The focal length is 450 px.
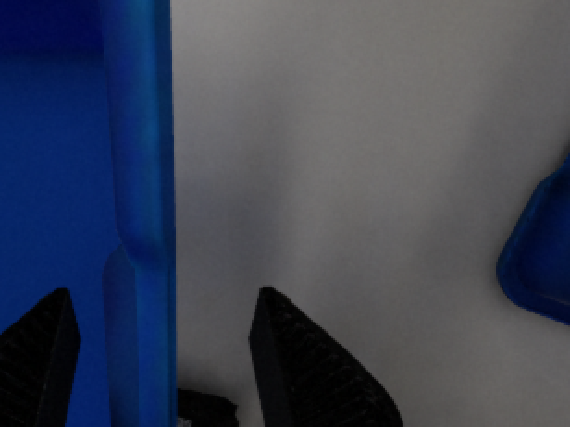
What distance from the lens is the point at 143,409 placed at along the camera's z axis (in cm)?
11.3

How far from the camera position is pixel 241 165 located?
1.011 feet

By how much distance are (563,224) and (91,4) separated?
0.935ft

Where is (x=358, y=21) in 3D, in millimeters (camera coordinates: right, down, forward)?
(37, -111, 296)

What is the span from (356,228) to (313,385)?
219mm

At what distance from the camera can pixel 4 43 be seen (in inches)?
5.67

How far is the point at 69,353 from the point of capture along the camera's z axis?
0.11 metres

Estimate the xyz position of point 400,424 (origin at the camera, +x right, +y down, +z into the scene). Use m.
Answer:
(0.024, 0.047, 0.105)

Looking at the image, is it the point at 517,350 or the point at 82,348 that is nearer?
the point at 82,348

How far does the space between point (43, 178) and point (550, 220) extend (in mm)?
288

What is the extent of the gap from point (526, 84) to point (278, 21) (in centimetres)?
14.6

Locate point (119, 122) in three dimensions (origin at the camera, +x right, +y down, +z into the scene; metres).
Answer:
(-0.034, -0.019, 0.089)

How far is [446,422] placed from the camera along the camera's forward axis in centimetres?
35.5

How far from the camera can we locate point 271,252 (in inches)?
12.66

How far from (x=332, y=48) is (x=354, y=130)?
0.05m

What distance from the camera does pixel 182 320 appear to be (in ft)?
1.08

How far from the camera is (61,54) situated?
156 mm

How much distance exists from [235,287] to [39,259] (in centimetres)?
17.1

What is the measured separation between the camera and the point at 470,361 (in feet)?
1.13
